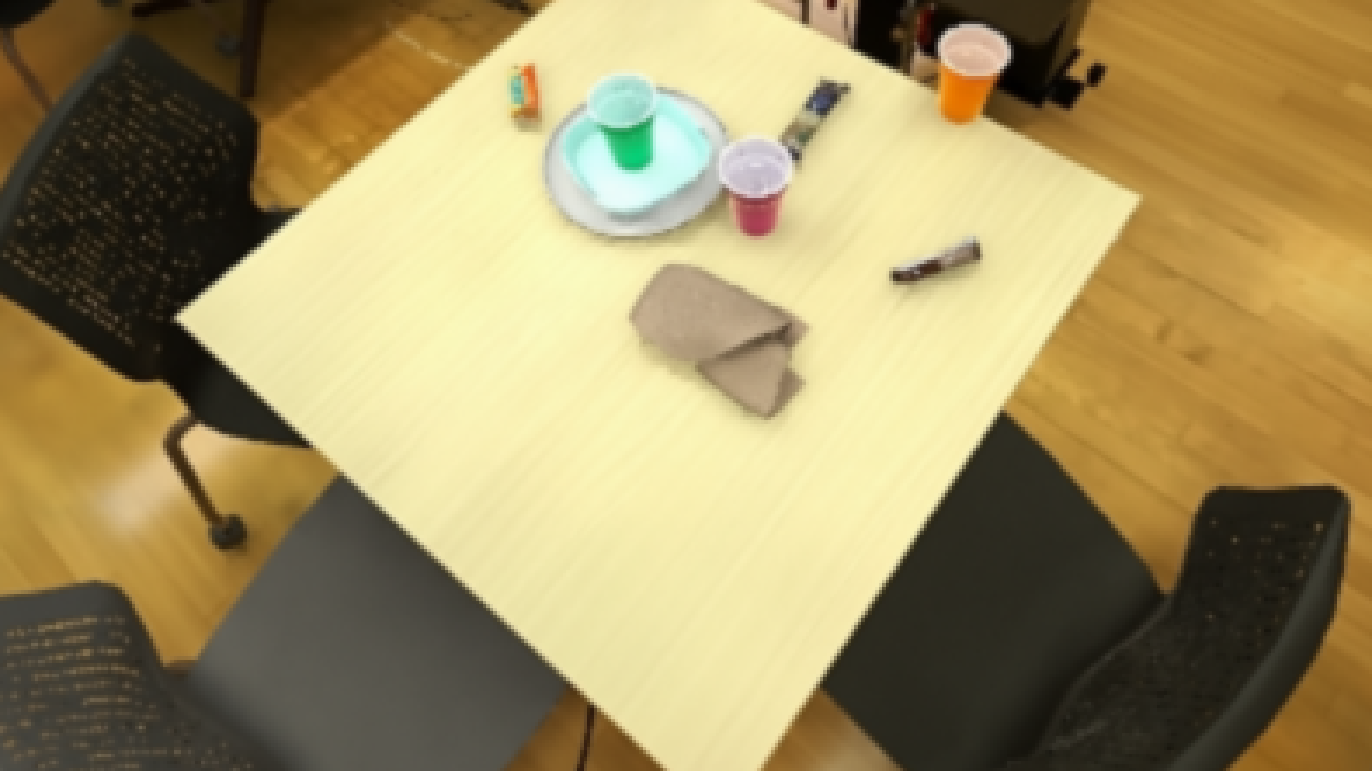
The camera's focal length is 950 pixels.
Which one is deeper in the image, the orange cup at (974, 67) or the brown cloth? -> The orange cup
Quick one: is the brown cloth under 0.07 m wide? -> Nope
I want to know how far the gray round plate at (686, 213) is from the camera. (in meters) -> Approx. 1.28 m
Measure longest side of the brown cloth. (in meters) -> Approx. 0.23 m
